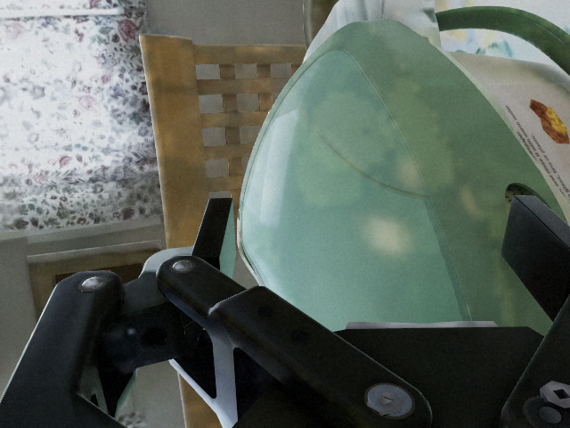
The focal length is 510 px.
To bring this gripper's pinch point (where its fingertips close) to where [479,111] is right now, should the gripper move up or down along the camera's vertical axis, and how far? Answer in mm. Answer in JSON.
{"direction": "up", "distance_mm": 42}

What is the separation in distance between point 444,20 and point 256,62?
2.094 feet

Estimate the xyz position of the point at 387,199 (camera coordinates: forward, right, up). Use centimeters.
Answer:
(23.3, 4.7, 0.7)

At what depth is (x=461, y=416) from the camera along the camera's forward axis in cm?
7.8

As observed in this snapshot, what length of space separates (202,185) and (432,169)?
0.774 metres

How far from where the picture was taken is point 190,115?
3.026 feet

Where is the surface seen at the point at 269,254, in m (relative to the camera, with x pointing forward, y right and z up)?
(0.320, -0.010, -0.026)

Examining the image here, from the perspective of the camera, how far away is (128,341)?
0.111 m

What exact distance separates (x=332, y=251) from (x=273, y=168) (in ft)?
0.244

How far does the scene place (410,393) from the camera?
0.075 meters

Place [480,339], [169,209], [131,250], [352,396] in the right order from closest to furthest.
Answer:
[352,396] < [480,339] < [169,209] < [131,250]

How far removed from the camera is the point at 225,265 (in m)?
0.135

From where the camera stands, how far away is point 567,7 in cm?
37.0

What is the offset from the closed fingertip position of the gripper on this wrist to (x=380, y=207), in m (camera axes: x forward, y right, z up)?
(0.065, 0.017, 0.001)

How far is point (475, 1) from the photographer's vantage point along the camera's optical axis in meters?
0.447

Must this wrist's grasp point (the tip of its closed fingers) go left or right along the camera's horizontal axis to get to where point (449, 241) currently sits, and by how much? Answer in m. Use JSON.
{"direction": "right", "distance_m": 0.040}

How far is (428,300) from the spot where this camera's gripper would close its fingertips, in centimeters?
7.0

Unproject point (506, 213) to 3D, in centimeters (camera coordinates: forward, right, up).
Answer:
(20.0, 8.7, 0.0)

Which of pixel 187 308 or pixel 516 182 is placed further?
pixel 516 182

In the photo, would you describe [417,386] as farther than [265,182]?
No

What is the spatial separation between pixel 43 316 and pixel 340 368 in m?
0.059

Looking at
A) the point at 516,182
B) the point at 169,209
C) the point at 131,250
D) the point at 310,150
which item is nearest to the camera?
the point at 516,182

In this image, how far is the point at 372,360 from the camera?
8.1 cm

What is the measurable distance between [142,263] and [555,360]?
61.93 inches

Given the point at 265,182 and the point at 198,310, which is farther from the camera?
the point at 265,182

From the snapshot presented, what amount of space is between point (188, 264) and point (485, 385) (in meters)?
0.065

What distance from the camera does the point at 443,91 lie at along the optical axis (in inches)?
8.83
